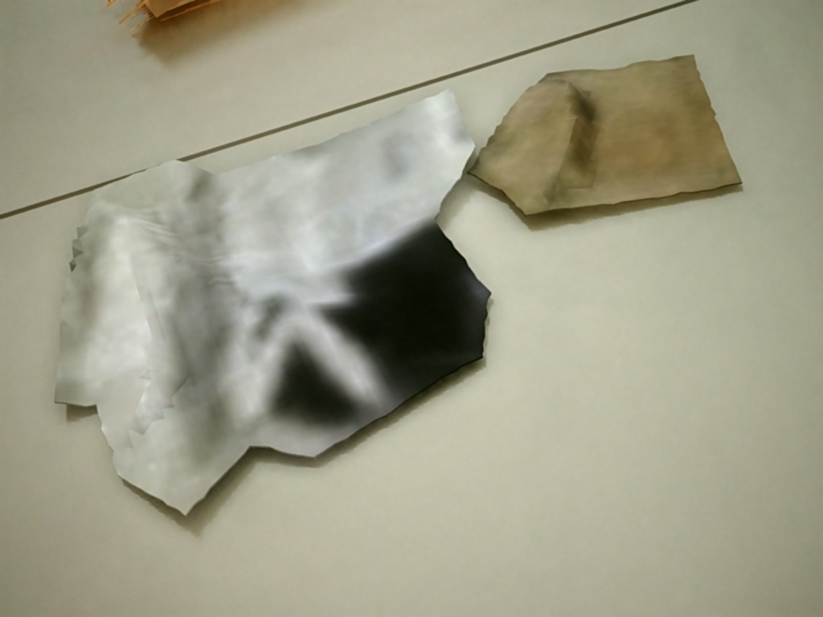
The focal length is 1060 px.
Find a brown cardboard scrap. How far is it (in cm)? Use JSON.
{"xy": [632, 122], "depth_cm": 33.6}
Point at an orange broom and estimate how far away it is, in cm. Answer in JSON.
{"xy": [157, 9], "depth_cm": 42.3}
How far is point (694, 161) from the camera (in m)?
0.32
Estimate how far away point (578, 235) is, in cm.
30.0
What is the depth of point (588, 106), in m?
0.34
